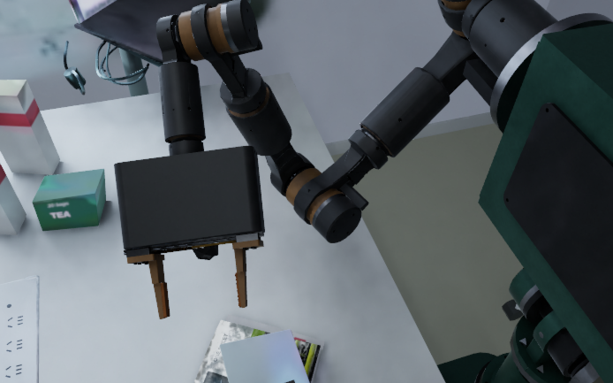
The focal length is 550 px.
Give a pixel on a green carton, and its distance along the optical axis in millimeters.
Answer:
(67, 190), 939 millimeters

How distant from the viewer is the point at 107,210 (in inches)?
39.95

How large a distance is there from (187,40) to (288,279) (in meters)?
0.472

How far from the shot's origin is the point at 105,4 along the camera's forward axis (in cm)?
122.8

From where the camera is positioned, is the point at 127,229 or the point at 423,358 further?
the point at 423,358

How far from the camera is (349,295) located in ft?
2.959

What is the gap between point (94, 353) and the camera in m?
0.824

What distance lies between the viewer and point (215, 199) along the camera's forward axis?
21.67 inches

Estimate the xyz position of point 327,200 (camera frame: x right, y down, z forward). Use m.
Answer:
(0.030, 0.012, 0.769)

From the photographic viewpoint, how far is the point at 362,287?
0.913m

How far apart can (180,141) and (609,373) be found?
0.484 m

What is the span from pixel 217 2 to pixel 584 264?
104.7 centimetres

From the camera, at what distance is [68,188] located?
943 mm

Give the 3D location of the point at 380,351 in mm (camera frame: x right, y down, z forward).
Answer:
(114, 245, 835)

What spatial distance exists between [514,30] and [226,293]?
578mm

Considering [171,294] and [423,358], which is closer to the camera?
[423,358]

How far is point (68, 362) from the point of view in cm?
81.4

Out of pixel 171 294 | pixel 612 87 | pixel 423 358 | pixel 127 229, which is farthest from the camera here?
pixel 171 294
